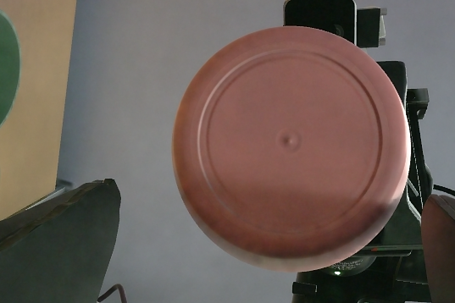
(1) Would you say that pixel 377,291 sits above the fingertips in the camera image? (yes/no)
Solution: No.
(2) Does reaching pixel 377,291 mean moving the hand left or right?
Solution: Right, I think.
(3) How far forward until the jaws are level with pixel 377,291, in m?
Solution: Around 0.08 m to go.
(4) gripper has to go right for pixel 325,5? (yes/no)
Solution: yes
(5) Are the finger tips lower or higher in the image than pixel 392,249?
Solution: The finger tips are higher in the image.
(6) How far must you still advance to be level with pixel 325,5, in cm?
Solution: Pixel 325,5: 18 cm.
